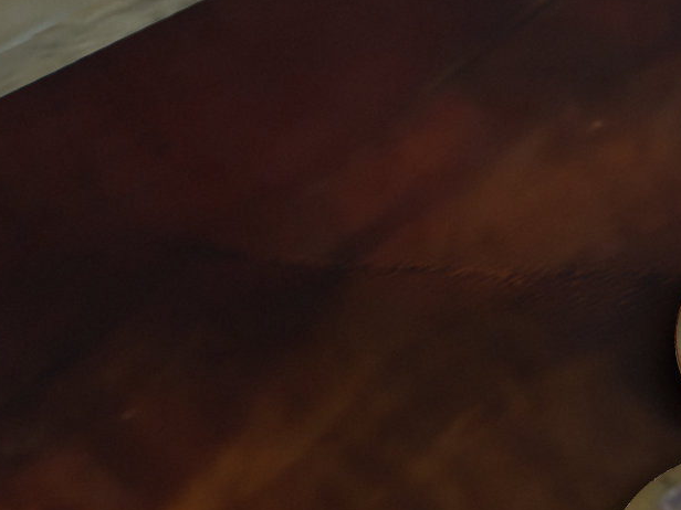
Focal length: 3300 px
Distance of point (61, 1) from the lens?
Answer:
~108.2 centimeters
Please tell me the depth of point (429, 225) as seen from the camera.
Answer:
~65.5 centimeters
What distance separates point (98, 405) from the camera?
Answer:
~63.6 centimeters
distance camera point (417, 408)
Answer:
~62.8 centimeters
